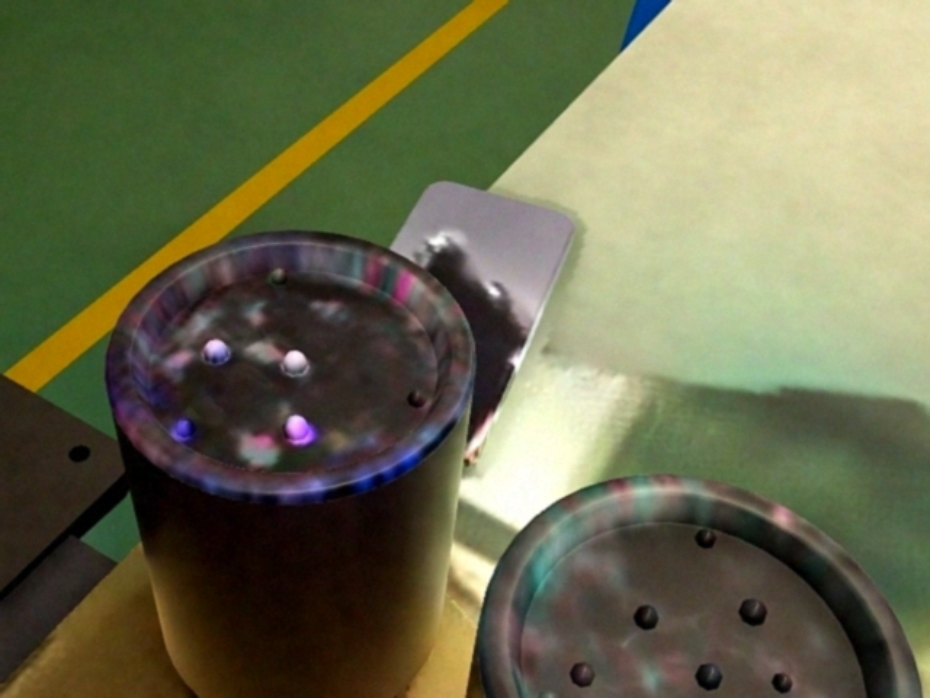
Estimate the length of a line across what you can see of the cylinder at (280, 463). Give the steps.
Actual size ~ 6.5 cm
Edge pixels: (123, 463), (463, 463)
Apparent size = 463 - 123 = 340 px
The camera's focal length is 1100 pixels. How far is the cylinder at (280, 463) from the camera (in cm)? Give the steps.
Distance from the camera = focal length * actual size / apparent size = 1100 * 6.5 / 340 = 21.0 cm
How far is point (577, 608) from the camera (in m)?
0.187
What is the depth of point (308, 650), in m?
0.231
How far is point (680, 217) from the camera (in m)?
0.416
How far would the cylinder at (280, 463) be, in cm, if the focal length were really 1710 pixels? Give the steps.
Distance from the camera = focal length * actual size / apparent size = 1710 * 6.5 / 340 = 32.7 cm
